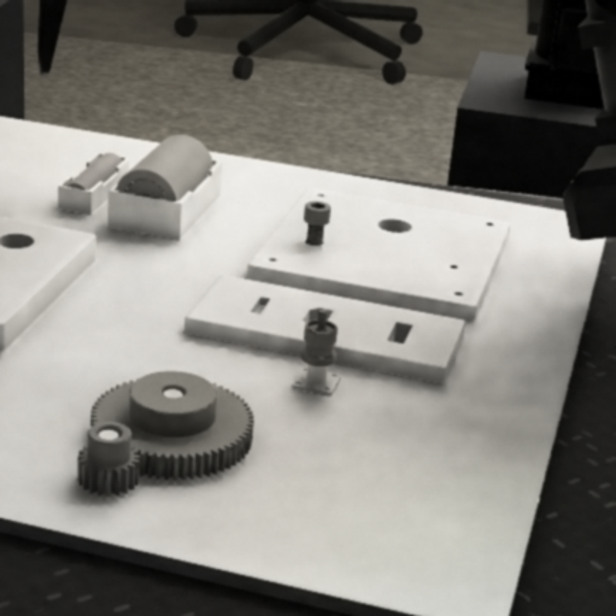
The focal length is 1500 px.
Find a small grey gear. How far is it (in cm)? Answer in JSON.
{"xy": [119, 471], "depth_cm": 54.1}
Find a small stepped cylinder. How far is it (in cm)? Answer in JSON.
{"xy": [317, 347], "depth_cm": 61.5}
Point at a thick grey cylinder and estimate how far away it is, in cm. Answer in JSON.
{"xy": [162, 173], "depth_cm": 74.5}
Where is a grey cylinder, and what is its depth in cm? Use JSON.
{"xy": [90, 176], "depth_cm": 78.0}
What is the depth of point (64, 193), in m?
0.773
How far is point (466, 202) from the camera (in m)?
0.823
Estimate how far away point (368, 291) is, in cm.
70.0
